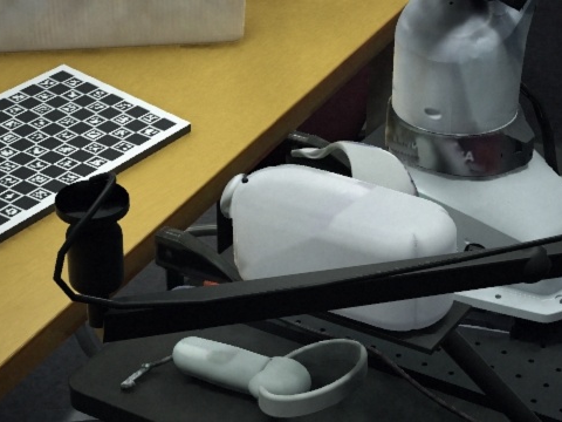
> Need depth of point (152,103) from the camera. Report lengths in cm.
About 170 cm.
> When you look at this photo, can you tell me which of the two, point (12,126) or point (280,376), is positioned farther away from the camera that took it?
Point (12,126).
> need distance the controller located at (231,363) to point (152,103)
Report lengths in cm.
About 45 cm.
